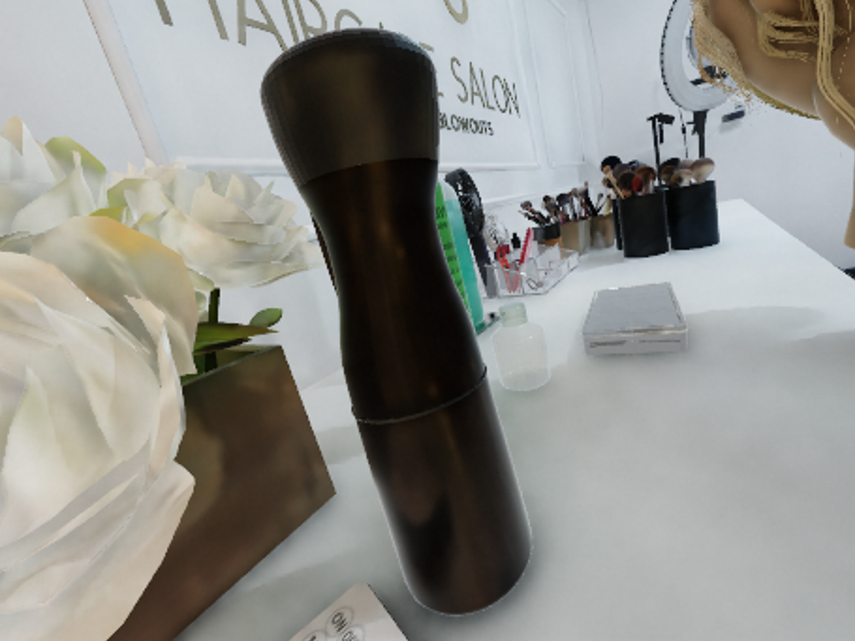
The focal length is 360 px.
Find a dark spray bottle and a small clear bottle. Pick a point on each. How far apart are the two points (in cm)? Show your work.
Dark spray bottle: at (461, 521), depth ≈ 11.6 cm
Small clear bottle: at (528, 350), depth ≈ 25.7 cm
Gap across the image ≈ 5.6 cm
Depth gap = 25.7 − 11.6 = 14.1 cm
Distance = √(gap across the image² + depth gap²) = √(5.6² + 14.1²) = 15.2 cm
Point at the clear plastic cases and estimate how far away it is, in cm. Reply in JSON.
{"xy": [656, 314], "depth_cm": 30.0}
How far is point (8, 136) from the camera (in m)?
0.123
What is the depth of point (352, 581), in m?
0.148
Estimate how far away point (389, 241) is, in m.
0.105
